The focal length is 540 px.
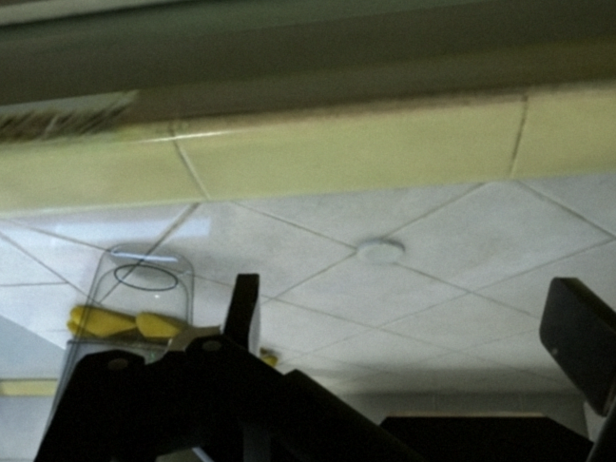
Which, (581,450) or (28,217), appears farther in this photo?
(28,217)

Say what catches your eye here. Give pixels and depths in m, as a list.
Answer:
- small white cap (382, 257): 0.352 m

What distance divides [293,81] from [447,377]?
48.2 cm

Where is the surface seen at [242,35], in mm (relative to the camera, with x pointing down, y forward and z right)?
(-102, 296, -34)

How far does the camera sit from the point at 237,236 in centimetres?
34.3

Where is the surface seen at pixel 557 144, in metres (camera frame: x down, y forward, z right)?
(-0.038, 0.246, 0.111)

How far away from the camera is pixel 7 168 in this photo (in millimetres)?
276

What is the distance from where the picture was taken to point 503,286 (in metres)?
0.396

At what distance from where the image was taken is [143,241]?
0.355 meters

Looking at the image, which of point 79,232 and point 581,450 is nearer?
point 581,450

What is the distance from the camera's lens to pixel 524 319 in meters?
0.454

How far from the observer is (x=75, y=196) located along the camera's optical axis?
0.294m

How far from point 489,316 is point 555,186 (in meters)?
0.191

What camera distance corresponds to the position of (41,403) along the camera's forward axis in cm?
80.5

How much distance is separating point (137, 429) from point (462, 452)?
6.3 cm

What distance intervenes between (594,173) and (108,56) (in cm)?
26.0

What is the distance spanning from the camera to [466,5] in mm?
279

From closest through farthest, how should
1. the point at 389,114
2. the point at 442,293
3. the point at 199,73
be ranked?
the point at 389,114, the point at 199,73, the point at 442,293
